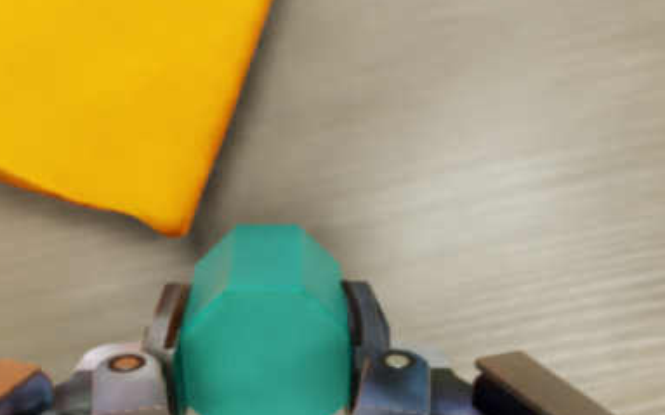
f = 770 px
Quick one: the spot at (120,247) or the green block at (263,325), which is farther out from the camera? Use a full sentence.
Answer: Of the green block at (263,325) and the spot at (120,247), the one farther from the camera is the spot at (120,247).
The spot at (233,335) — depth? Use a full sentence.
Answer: From where the picture was taken, the spot at (233,335) is about 15.6 cm away.
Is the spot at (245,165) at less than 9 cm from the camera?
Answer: nope
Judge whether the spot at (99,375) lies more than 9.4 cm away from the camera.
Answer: yep
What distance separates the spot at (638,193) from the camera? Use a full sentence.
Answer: From where the picture was taken, the spot at (638,193) is about 20.5 cm away.
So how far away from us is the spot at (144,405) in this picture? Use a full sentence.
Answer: Along the camera's viewing axis, the spot at (144,405) is 12.2 cm out.
